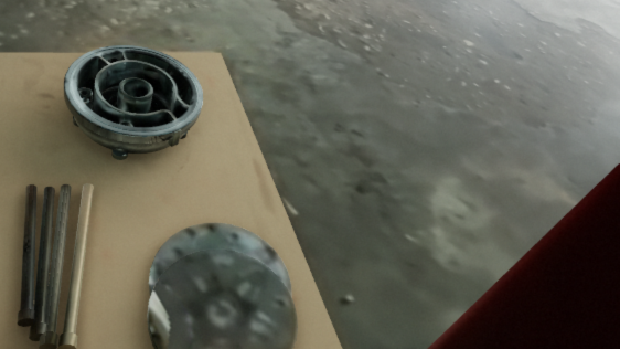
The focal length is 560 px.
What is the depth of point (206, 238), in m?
0.398
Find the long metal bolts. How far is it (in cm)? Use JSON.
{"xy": [45, 325], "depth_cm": 32.1}
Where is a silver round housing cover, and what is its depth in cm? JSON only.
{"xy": [107, 93], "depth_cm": 46.4}
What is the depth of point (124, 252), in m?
0.377
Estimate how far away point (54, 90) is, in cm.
46.4
